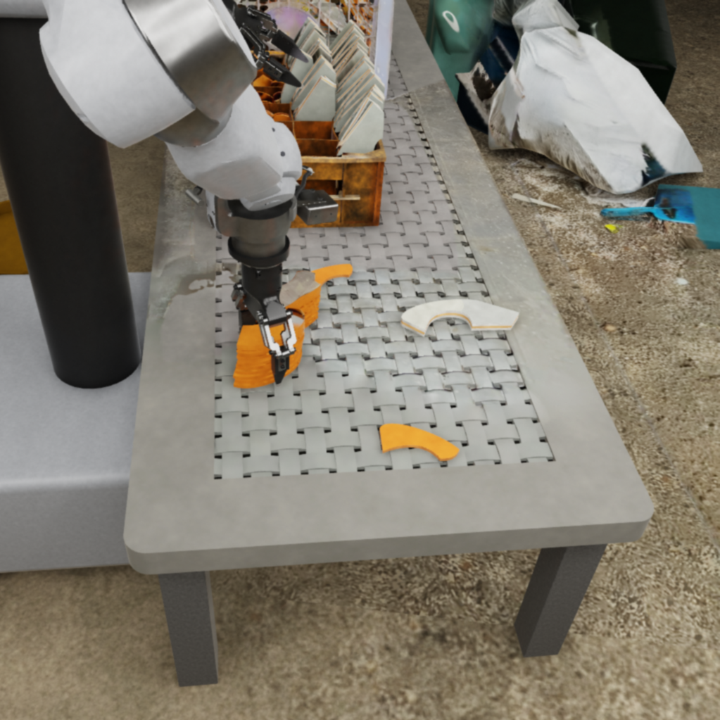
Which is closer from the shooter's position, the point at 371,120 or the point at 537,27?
the point at 371,120

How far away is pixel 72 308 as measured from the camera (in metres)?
1.089

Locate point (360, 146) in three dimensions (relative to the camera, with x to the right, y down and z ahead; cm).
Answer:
(0.1, -33.8, 127.6)

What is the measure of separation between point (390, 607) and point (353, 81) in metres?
0.873

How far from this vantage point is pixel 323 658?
117.7 centimetres

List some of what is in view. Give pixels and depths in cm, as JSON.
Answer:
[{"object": "white sack", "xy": [558, 84], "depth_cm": 206.7}, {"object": "blue dustpan", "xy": [682, 212], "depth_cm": 213.1}, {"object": "grey layered blank", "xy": [364, 140], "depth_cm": 127.0}]

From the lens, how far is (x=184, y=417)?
3.295ft

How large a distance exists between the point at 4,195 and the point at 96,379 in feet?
3.633

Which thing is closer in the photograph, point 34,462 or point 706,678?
point 34,462

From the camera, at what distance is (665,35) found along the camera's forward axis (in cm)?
232.6

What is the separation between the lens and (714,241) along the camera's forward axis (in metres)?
2.048

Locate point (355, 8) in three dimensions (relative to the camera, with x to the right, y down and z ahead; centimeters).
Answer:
(-0.9, -71.2, 163.3)

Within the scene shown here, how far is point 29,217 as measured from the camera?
0.999 meters

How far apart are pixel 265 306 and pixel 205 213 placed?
44.8cm

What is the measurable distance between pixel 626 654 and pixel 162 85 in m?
1.076

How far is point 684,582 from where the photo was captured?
51.65 inches

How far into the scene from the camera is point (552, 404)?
1.062 metres

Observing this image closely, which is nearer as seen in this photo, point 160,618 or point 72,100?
point 72,100
